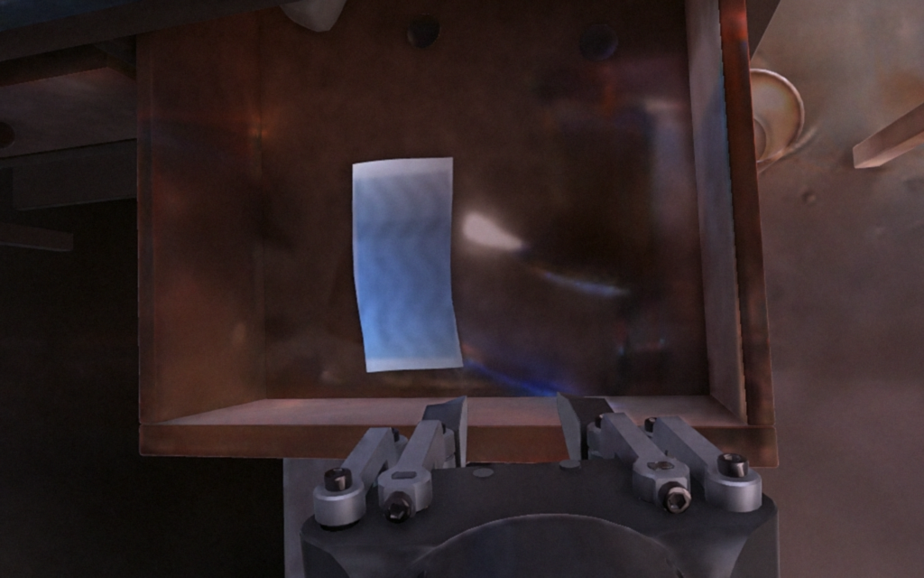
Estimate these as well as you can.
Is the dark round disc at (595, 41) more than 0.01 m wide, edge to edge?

yep

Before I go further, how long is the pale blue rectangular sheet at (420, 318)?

approx. 0.146 m

